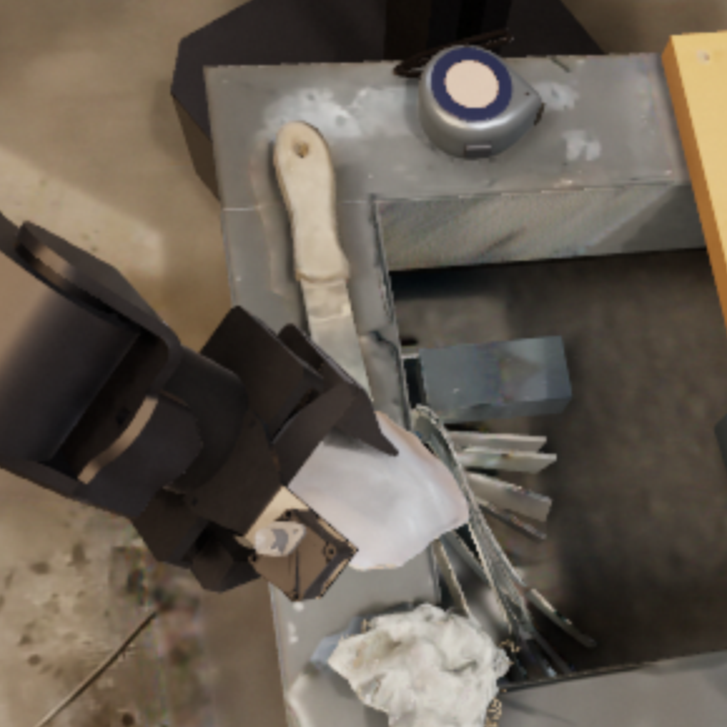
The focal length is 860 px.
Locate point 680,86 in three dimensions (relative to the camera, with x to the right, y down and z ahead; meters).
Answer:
(0.214, -0.180, 0.595)

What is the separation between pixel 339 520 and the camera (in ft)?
1.367

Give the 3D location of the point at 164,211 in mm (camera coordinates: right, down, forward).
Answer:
(-327, -239, 1621)

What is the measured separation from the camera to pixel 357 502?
41.6cm

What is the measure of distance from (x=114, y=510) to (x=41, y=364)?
68mm

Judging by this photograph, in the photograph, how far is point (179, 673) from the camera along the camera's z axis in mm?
1342

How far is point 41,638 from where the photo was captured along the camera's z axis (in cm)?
136.1

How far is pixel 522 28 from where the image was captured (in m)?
1.479

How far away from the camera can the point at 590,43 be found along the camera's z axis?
1.474 meters

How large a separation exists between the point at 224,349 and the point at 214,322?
117.2 centimetres

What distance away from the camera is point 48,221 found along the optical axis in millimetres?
1609

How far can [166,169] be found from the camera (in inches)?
64.96

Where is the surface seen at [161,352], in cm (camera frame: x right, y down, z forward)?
(-7.0, -0.1, 33.1)

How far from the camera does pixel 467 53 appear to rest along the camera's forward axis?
1.887ft
